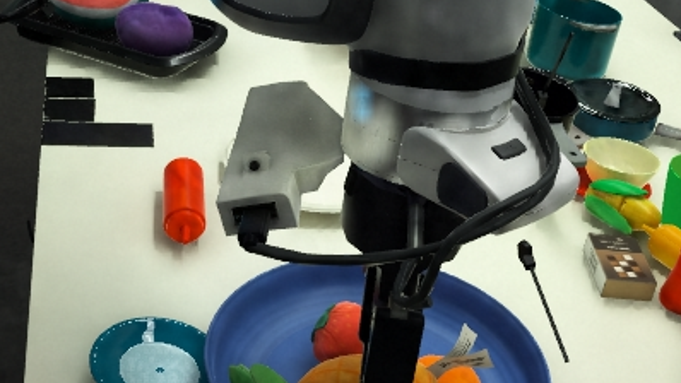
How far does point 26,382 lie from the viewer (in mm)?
721

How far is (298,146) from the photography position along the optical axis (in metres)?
0.541

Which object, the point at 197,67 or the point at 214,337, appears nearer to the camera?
the point at 214,337

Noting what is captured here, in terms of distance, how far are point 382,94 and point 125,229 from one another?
0.447 metres

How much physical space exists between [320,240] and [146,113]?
27.7 cm

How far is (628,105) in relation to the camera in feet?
3.897

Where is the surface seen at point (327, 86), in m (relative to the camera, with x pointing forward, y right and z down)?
(1.192, -0.015, -0.123)

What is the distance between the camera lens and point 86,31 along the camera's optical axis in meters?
1.229

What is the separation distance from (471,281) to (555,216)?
0.159m

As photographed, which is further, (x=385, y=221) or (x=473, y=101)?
(x=385, y=221)

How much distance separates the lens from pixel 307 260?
18.49 inches

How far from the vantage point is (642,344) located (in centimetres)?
84.1

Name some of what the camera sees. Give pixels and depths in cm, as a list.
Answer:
- small teal plate (170, 373): 73.6 cm

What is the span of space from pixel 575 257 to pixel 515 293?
95 millimetres

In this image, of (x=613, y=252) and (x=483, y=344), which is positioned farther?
(x=613, y=252)

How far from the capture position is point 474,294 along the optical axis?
815 mm

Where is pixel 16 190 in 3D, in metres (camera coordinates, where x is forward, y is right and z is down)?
(2.320, -0.725, -0.002)

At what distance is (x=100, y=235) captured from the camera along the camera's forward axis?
88.2 cm
